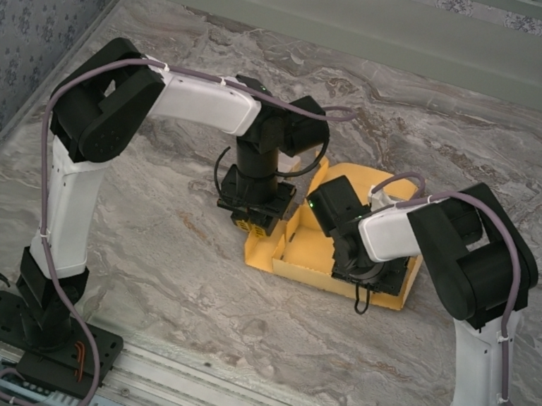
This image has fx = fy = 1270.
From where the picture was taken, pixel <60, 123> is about 1.49 meters away.
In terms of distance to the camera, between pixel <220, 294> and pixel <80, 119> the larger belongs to pixel <220, 294>.
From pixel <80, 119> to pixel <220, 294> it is 0.44 meters.
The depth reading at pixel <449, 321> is 1.77 meters.
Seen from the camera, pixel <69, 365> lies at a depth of 1.69 meters.
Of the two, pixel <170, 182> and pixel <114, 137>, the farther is pixel <170, 182>.
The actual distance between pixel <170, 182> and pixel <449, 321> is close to 0.48 meters.
